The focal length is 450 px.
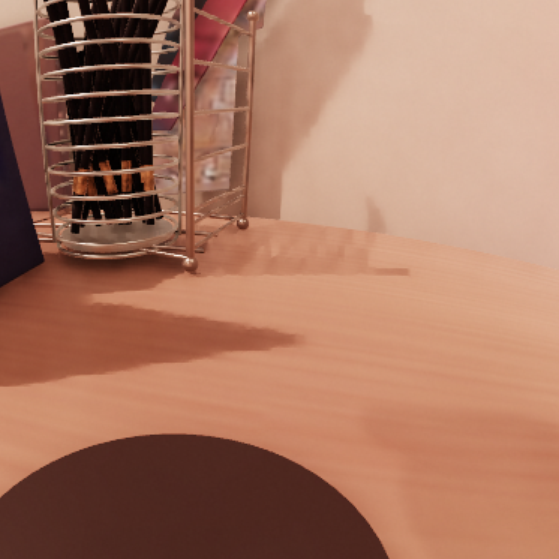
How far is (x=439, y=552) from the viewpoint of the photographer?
0.283 feet

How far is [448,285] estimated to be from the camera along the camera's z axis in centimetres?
24.5

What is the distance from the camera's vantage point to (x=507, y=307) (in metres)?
0.227

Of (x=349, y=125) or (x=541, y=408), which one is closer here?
(x=541, y=408)

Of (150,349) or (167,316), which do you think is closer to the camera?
(150,349)

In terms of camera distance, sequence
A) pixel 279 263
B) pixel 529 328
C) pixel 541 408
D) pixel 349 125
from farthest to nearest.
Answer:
1. pixel 349 125
2. pixel 279 263
3. pixel 529 328
4. pixel 541 408

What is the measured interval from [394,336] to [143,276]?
0.397 feet

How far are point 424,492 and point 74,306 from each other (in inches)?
6.04

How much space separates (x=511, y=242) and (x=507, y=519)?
0.268 m

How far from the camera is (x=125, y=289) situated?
199mm

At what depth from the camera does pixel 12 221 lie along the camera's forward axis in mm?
196

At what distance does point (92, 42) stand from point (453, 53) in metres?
0.231

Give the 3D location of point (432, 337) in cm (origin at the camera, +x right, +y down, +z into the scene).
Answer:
(6.5, 2.2, 18.4)

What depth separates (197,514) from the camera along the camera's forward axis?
3.38 inches

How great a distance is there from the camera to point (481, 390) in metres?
0.151

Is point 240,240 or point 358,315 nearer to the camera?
point 358,315

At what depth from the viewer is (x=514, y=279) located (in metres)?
0.274

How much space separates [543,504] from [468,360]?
74mm

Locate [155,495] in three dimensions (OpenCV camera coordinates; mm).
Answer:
(-27, 47, 89)

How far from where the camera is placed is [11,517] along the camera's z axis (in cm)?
7.5

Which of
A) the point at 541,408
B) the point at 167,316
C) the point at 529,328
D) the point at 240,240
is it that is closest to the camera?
the point at 541,408

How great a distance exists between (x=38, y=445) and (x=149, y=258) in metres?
0.148

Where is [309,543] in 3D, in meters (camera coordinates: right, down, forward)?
(0.008, 0.053, 0.082)
